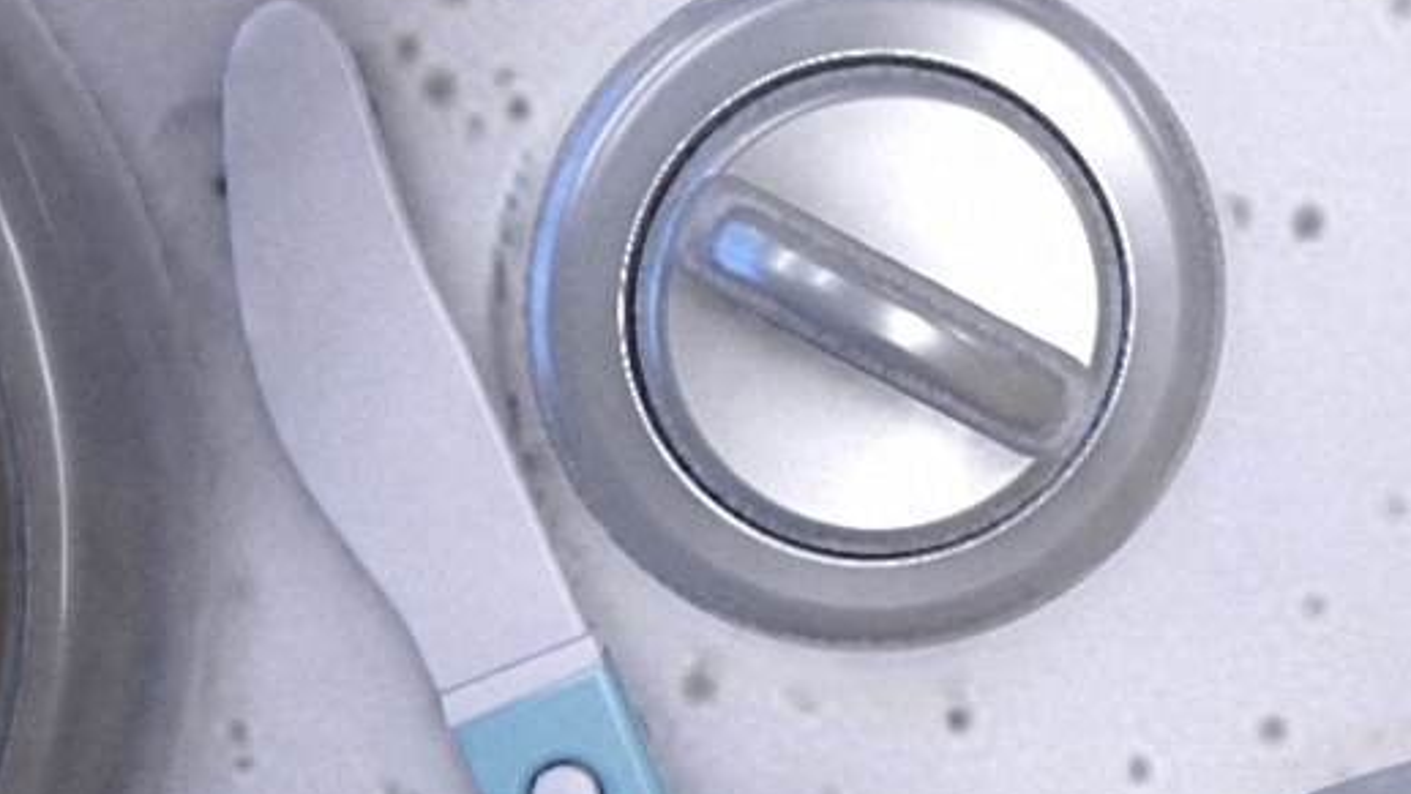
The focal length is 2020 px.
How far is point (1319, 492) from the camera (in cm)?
16.2
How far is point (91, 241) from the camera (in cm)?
15.3
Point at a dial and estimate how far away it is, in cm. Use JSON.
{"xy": [809, 350], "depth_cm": 15.0}
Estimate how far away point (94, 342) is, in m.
0.153
